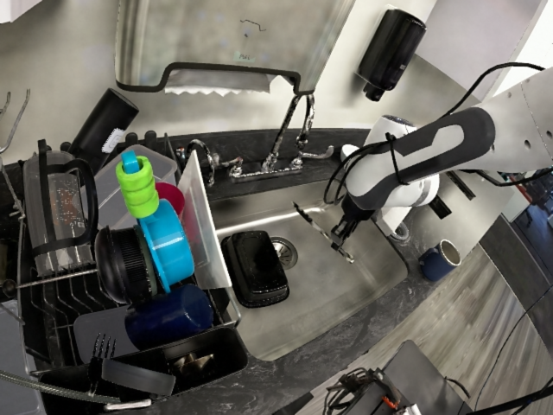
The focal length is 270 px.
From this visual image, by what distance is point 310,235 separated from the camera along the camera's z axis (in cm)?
88.0

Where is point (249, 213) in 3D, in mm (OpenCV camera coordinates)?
(-79, 16, 796)

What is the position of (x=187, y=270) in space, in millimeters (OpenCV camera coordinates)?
(-101, 71, 293)

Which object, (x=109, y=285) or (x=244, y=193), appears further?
(x=244, y=193)

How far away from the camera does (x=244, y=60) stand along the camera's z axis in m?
0.332

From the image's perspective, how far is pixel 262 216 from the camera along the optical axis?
841mm

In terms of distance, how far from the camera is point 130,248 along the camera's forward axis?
284 mm

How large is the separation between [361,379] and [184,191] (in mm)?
517

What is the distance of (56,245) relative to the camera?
0.284 metres

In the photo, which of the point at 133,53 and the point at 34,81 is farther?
the point at 34,81

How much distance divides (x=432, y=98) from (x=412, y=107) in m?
0.157

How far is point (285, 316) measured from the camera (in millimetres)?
664

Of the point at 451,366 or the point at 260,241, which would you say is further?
the point at 451,366

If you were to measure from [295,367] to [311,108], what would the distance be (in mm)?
497

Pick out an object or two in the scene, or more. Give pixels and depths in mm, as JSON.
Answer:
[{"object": "black ribbed lid", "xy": [127, 279], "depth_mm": 275}, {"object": "black plastic container", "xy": [250, 268], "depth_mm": 667}, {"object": "blue saucepan", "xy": [160, 218], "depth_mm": 277}, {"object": "utensil", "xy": [311, 221], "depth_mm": 711}, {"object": "black travel mug", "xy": [107, 111], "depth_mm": 372}, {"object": "glass french press", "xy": [45, 190], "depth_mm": 287}]

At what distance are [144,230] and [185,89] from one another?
0.238 m

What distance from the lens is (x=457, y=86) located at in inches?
43.79

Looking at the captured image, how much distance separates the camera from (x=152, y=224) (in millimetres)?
270
